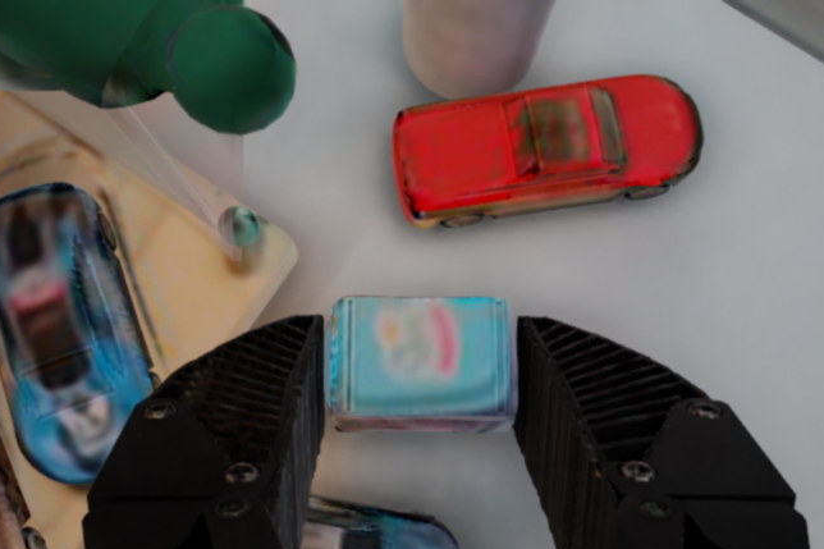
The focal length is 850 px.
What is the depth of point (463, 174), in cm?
19.5
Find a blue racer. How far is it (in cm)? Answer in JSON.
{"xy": [67, 302], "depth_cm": 17.3}
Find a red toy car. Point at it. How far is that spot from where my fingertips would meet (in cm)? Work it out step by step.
Where the fingertips would meet: at (419, 370), depth ~ 18.5 cm
Red toy car: at (567, 160), depth ~ 19.1 cm
Forward = object depth - fingertip depth = 19.1 - 18.5 = 0.6 cm
Right of the fingertips ~ 3.4 cm
Down from the fingertips ~ -4.6 cm
Straight-line distance = sqrt(forward**2 + right**2 + down**2) = sqrt(0.6**2 + 3.4**2 + (-4.6)**2) = 5.8 cm
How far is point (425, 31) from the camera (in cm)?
19.0
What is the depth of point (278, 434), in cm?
13.1
